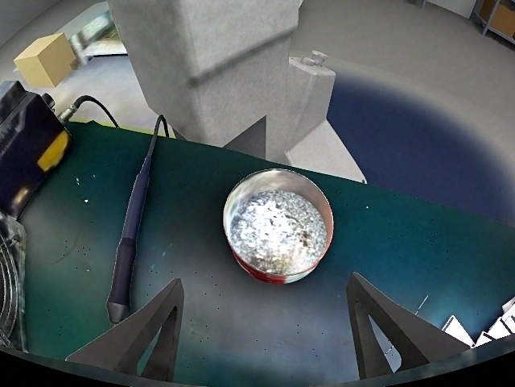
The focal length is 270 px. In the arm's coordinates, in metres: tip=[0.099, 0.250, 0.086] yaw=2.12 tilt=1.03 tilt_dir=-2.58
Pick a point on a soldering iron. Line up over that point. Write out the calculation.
Soldering iron: pixel (123, 265)
Going straight down, the gripper lands at: (264, 302)
Error right in the picture: about -0.119 m
Error up in the picture: about 0.021 m
Picture right, in the arm's axes = (cos(yaw), sin(yaw)) = (cos(2.12), sin(2.12)) = (-0.522, 0.853)
Picture up, in the arm's axes = (-sin(yaw), cos(yaw)) = (-0.853, -0.522)
Move = error right * picture right + error up * picture up = -0.119 * (-0.522, 0.853) + 0.021 * (-0.853, -0.522) = (0.044, -0.112) m
New position = tip + move = (0.099, 0.250) + (0.044, -0.112) = (0.143, 0.138) m
Distance to move = sqrt(0.044^2 + (-0.112)^2) = 0.120 m
Lined up before the move (within 0.02 m)? 0.120 >= 0.02, so no
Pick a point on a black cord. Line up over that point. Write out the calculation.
Black cord: pixel (84, 99)
Going straight down, the gripper lands at: (264, 302)
Error right in the picture: about -0.244 m
Error up in the picture: about 0.233 m
Picture right, in the arm's axes = (cos(yaw), sin(yaw)) = (cos(2.12), sin(2.12)) = (-0.522, 0.853)
Picture up, in the arm's axes = (-sin(yaw), cos(yaw)) = (-0.853, -0.522)
Move = error right * picture right + error up * picture up = -0.244 * (-0.522, 0.853) + 0.233 * (-0.853, -0.522) = (-0.071, -0.330) m
New position = tip + move = (0.099, 0.250) + (-0.071, -0.330) = (0.028, -0.080) m
Distance to move = sqrt((-0.071)^2 + (-0.330)^2) = 0.338 m
Lined up before the move (within 0.02 m)? 0.338 >= 0.02, so no
